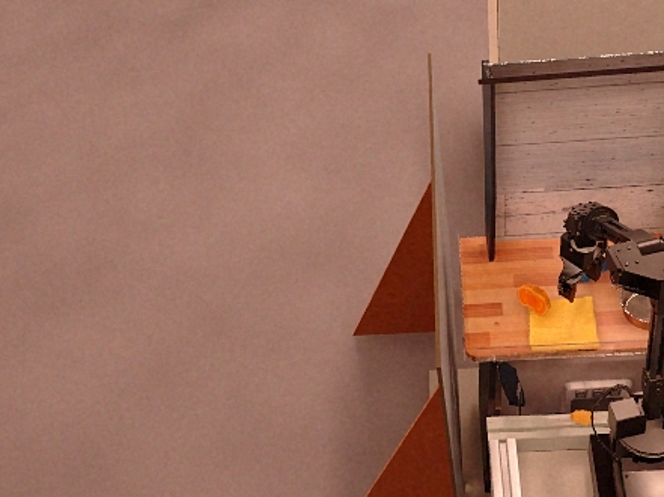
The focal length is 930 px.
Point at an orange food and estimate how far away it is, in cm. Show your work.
Pixel: (532, 297)
Edges: (521, 286), (547, 312)
Span in the image = sqrt((547 - 521)^2 + (312 - 286)^2) = 37 px
Actual span: about 5.9 cm
Depth = focal length * actual span / span in the image = 930 * 5.9 / 37 = 148.3 cm
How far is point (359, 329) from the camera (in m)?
2.18
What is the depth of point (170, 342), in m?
2.25
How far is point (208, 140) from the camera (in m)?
2.77
